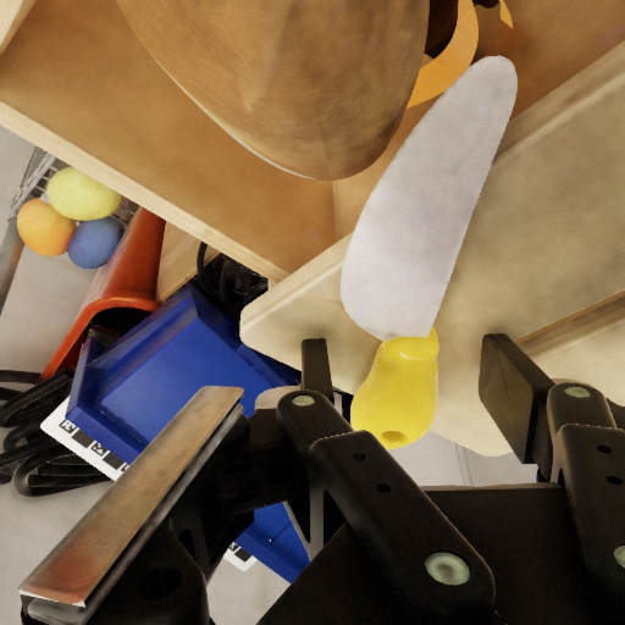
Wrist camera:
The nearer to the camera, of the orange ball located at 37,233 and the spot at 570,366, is the spot at 570,366.
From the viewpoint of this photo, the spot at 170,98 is 0.158 meters away.
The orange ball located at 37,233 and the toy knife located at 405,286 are 0.651 meters apart.
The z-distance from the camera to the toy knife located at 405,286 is 0.139 meters.
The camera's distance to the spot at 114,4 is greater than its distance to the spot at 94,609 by 0.087 meters.
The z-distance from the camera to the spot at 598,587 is 0.073 meters.
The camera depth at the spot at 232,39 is 0.076 meters.
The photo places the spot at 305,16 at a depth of 0.072 meters.
